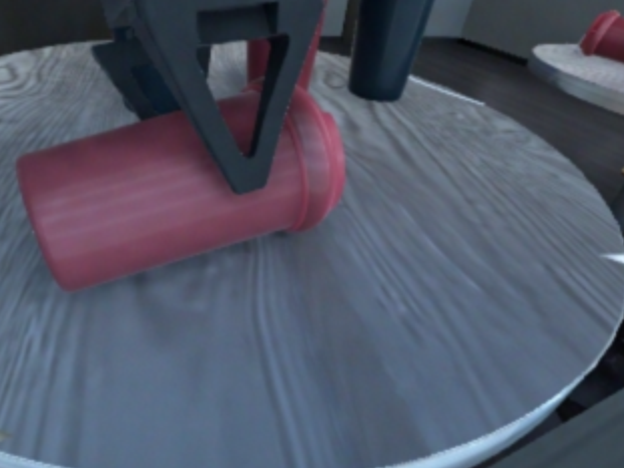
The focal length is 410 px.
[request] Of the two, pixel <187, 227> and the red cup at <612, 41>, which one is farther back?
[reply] the red cup at <612, 41>
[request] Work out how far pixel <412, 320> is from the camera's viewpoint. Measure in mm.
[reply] roughly 209 millimeters
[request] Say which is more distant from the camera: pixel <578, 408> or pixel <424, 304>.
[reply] pixel <578, 408>
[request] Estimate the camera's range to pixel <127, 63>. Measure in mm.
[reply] roughly 213 millimeters
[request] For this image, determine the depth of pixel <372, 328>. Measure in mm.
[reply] roughly 200 millimeters
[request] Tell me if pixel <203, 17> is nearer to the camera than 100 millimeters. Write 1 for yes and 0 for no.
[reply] 0
